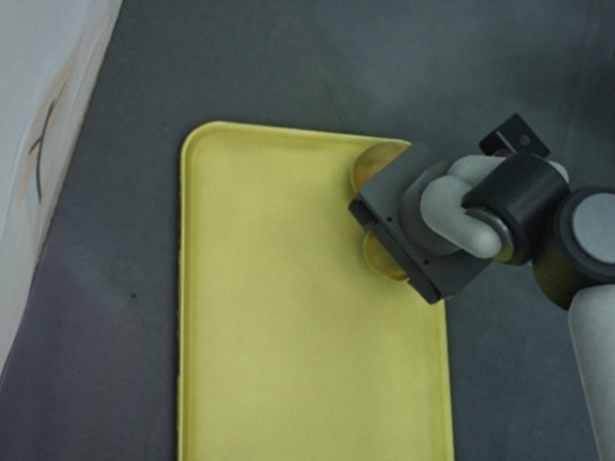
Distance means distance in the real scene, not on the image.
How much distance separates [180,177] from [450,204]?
0.255 m

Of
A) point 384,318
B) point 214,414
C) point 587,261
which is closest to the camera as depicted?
point 587,261

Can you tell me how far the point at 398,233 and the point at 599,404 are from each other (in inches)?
8.63

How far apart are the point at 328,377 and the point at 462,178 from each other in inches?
8.98

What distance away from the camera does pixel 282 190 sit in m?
0.913

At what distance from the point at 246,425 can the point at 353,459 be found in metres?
0.089

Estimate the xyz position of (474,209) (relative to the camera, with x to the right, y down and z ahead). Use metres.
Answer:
(0.103, -0.013, 0.684)

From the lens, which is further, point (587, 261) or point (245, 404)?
point (245, 404)

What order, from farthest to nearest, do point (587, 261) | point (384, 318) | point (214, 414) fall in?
point (384, 318)
point (214, 414)
point (587, 261)

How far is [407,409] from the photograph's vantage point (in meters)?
0.895

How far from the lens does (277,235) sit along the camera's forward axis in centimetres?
90.1

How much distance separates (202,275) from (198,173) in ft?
0.275

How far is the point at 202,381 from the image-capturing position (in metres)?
0.851

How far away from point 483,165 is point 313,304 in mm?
224

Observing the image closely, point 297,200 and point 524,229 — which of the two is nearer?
point 524,229

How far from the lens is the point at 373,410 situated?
886 millimetres

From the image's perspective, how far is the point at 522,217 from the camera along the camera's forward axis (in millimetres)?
668

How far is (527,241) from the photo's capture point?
67.1 centimetres

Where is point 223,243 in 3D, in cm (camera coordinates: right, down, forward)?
(-6.6, 1.0, 88.5)

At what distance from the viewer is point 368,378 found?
35.10 inches

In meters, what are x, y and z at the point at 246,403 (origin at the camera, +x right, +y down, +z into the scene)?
(-0.046, 0.132, 0.856)

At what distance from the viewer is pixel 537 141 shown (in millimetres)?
825
